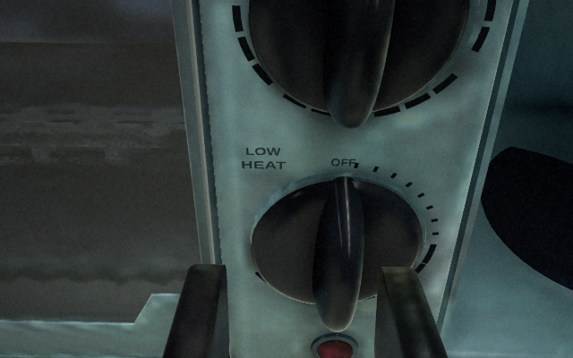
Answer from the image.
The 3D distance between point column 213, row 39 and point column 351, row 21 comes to 3.0 cm.
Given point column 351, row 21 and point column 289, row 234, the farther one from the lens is point column 289, row 234.
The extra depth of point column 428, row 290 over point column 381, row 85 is 4.2 cm.
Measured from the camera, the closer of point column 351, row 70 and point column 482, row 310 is point column 351, row 70.
